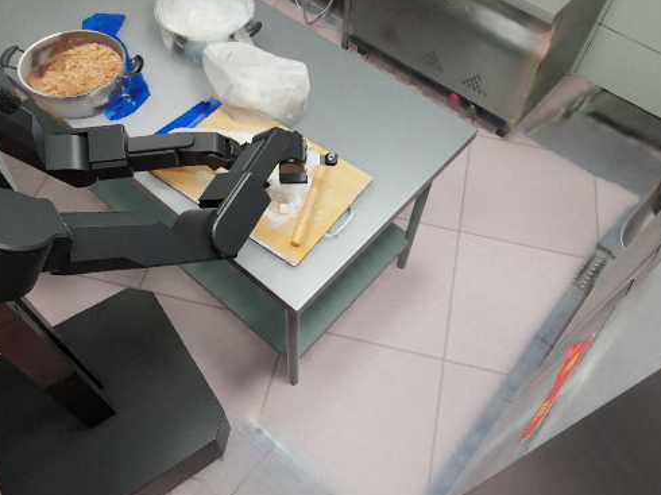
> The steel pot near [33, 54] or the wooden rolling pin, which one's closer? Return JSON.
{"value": "wooden rolling pin"}
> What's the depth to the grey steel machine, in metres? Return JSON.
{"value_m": 2.50}
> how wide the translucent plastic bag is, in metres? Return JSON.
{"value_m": 0.21}
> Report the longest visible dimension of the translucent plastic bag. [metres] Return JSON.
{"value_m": 0.31}
